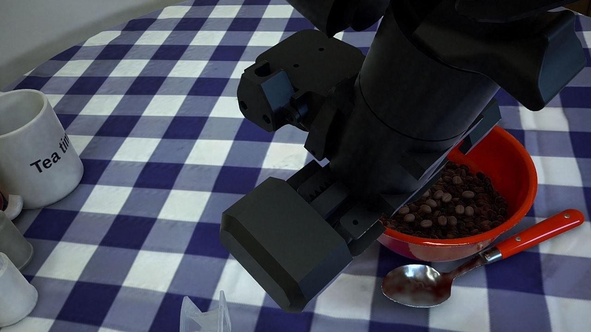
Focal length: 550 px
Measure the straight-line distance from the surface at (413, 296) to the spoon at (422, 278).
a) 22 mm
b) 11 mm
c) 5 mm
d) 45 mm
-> a) 22 mm
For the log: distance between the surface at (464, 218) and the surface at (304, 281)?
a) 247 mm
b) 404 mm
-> a) 247 mm
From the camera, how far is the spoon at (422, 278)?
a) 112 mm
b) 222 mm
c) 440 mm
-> c) 440 mm
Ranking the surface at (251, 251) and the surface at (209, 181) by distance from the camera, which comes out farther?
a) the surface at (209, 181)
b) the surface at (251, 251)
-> a) the surface at (209, 181)
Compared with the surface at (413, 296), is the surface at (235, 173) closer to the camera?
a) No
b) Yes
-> a) No
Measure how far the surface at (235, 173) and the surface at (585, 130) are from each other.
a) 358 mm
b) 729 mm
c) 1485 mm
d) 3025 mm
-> a) 358 mm
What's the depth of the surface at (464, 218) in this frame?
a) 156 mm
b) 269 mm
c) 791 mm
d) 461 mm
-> d) 461 mm
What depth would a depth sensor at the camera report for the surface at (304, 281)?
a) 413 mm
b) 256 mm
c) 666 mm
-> b) 256 mm
